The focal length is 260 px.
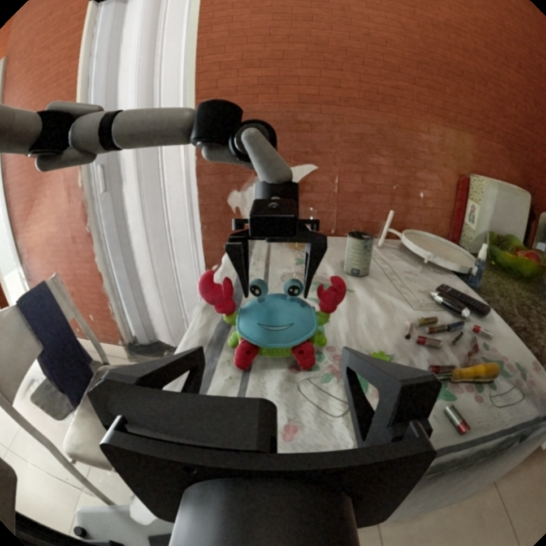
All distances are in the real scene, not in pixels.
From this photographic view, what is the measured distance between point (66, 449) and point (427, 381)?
2.892 feet

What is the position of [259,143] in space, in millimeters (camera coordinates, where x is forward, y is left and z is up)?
(262, 16, 145)

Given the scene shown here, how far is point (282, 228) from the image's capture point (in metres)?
0.216

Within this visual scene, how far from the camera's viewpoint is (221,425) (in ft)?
0.214

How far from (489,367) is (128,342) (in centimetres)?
168.5

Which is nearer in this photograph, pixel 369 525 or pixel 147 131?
pixel 369 525

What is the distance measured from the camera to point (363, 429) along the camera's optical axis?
0.366ft

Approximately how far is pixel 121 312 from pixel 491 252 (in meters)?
1.836

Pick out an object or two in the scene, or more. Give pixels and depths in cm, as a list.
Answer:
- yellow handled screwdriver [491, 371]: 27.6 cm
- white chair [8, 335]: 40.6 cm
- round tray [458, 257]: 71.7 cm

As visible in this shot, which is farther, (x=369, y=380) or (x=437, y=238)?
(x=437, y=238)

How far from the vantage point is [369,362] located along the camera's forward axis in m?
0.110

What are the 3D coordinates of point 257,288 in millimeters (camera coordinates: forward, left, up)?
(324, 20, -20)

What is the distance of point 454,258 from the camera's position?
70.3 cm

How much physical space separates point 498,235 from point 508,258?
0.201 meters

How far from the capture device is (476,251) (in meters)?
0.809

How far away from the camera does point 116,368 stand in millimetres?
88

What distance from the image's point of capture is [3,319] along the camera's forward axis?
15.60 inches

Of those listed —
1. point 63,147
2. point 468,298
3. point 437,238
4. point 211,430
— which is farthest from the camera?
point 437,238
